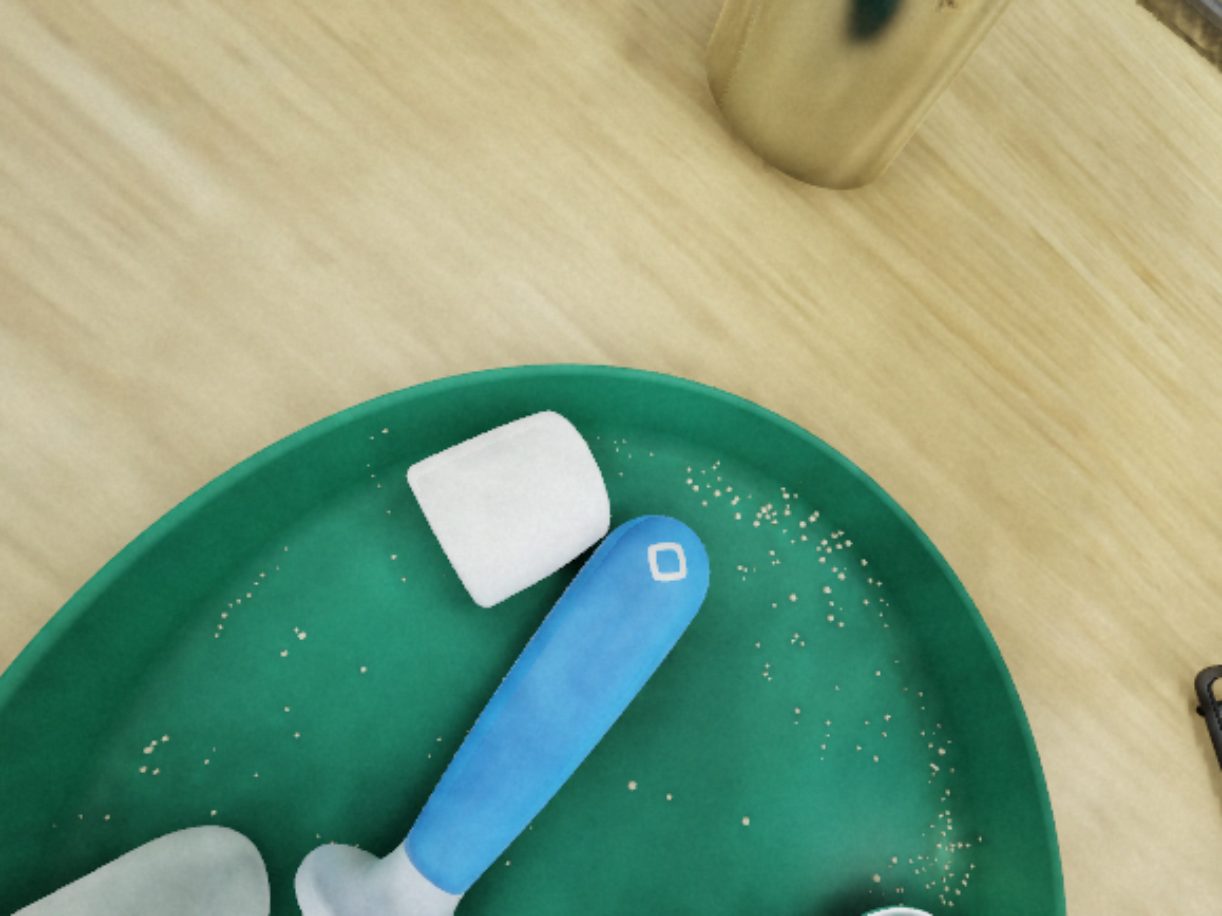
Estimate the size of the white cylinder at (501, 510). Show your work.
Physical span ≈ 2.9 cm
Opposite edges: (439, 542), (597, 463)
Span in pixels = √((597 − 439)² + (542 − 463)²) = 177 px
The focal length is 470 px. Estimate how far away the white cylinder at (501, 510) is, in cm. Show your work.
Distance = focal length × physical span ÷ span in pixels = 470 × 2.9 ÷ 177 = 7.7 cm
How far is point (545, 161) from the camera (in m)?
0.133
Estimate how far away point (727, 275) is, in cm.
14.1
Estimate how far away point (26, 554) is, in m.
0.082
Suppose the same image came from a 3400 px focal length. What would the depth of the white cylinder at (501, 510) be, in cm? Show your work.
Distance = focal length × physical span ÷ span in pixels = 3400 × 2.9 ÷ 177 = 55.7 cm
